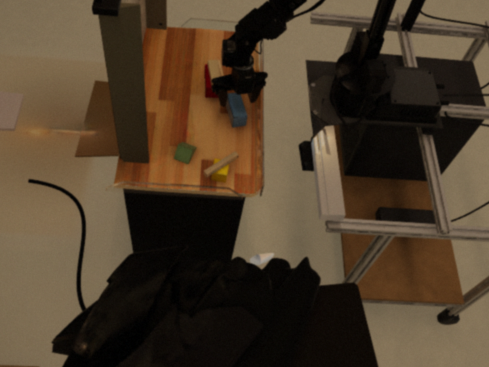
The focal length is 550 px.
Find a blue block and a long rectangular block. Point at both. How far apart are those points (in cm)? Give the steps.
Blue block: at (240, 120), depth ≈ 102.5 cm
Long rectangular block: at (207, 171), depth ≈ 93.2 cm
Offset in the image plane ≈ 10.5 cm
Depth offset = 102.5 - 93.2 = 9.3 cm
Straight-line distance = √(offset in the image plane² + depth offset²) = √(10.5² + 9.3²) = 14.0 cm
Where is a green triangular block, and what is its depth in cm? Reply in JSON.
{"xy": [184, 149], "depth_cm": 98.0}
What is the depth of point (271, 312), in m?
0.86
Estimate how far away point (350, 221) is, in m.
0.97
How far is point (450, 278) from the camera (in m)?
1.31
